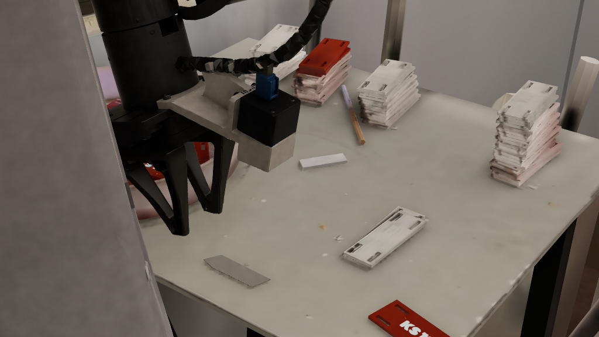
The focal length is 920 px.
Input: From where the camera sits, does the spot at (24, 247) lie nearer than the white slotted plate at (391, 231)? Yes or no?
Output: yes
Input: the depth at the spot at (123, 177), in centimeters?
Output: 27.1
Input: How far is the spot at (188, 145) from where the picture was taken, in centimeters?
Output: 69.9
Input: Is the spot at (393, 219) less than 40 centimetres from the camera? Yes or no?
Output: no
